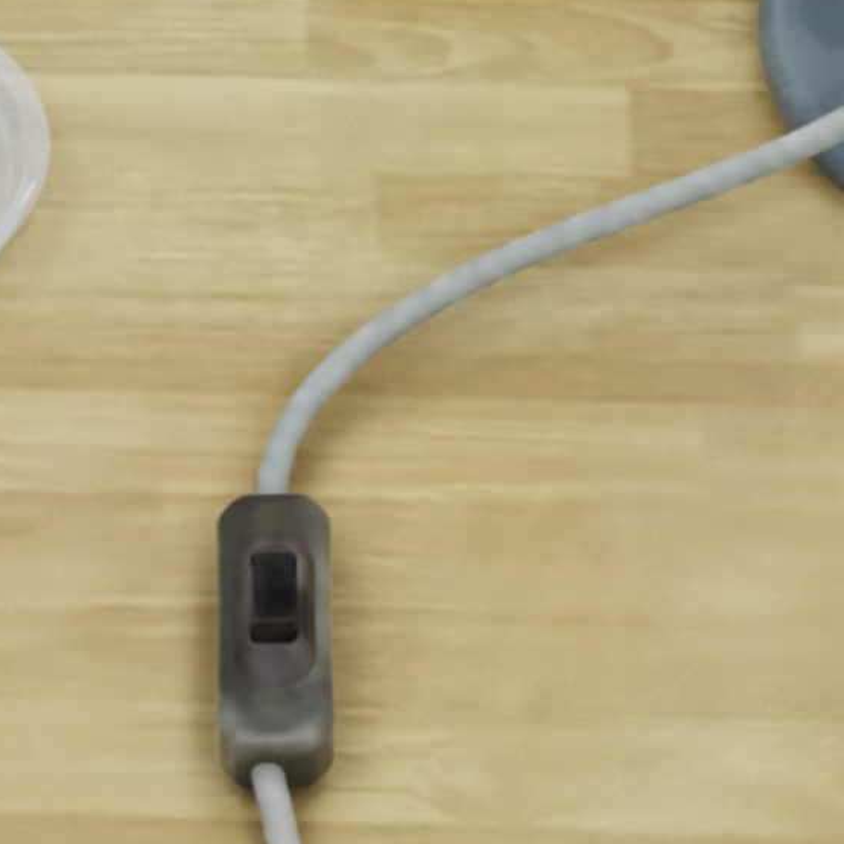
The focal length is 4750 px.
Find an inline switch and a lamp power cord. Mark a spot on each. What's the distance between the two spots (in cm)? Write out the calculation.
Inline switch: at (282, 723), depth ≈ 86.6 cm
Lamp power cord: at (753, 160), depth ≈ 94.0 cm
Offset in the image plane ≈ 14.8 cm
Depth offset = 94.0 - 86.6 = 7.4 cm
Distance = √(offset in the image plane² + depth offset²) = √(14.8² + 7.4²) = 16.5 cm
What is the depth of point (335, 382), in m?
0.927
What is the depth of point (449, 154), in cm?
98.2
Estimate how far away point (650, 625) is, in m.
0.901
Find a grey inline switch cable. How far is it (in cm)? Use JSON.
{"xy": [268, 794], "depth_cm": 86.6}
